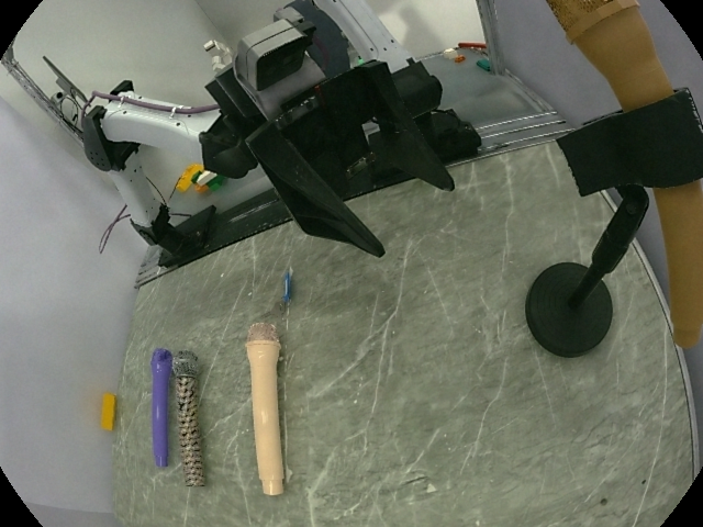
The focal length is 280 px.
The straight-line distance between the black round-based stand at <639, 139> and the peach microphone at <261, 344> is 40.6 centimetres.
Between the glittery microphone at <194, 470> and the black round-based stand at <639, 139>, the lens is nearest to the black round-based stand.
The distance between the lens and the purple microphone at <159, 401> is 38.9 centimetres.
